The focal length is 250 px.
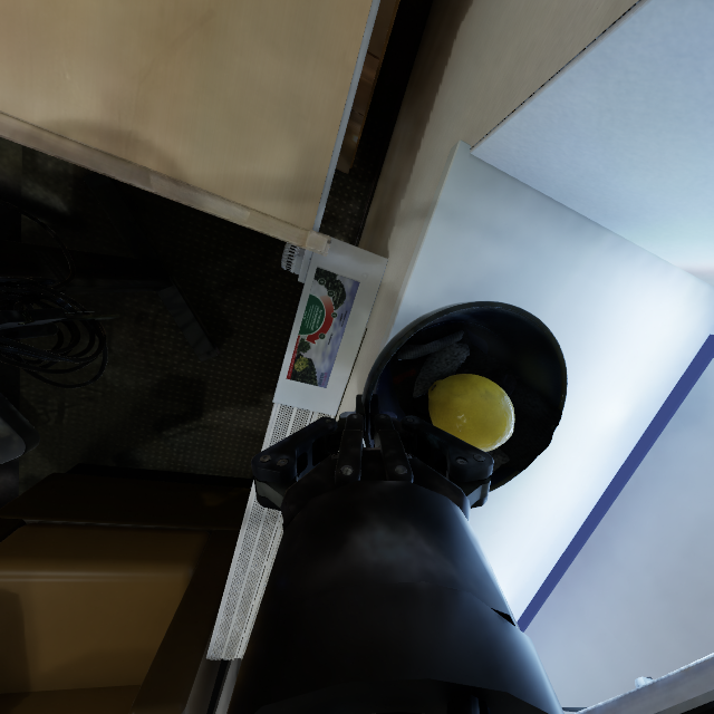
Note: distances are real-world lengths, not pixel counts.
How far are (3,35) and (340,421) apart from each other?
46.6 centimetres

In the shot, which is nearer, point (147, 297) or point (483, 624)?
point (483, 624)

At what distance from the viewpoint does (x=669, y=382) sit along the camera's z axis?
1.191 ft

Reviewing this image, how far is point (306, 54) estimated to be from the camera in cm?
26.1

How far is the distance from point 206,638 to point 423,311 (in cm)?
98.1

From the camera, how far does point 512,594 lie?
0.452m

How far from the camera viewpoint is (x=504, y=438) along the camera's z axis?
7.75 inches

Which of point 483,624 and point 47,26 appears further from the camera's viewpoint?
point 47,26

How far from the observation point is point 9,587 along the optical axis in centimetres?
67.3

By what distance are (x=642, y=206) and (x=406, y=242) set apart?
0.229 m

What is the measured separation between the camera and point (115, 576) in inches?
28.27

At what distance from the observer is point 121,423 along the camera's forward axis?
1020mm

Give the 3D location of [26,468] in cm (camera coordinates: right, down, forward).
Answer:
(-136.8, 45.9, 101.5)

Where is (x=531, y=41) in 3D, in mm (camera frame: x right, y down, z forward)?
(131, -236, 184)

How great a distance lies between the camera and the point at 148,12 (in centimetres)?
23.5

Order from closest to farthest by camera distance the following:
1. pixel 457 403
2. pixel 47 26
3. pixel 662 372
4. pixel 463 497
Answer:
pixel 463 497
pixel 457 403
pixel 47 26
pixel 662 372

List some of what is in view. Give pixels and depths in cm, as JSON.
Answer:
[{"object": "dark blue bowl", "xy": [547, 378], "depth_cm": 22.8}]

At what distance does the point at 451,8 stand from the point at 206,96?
0.549m
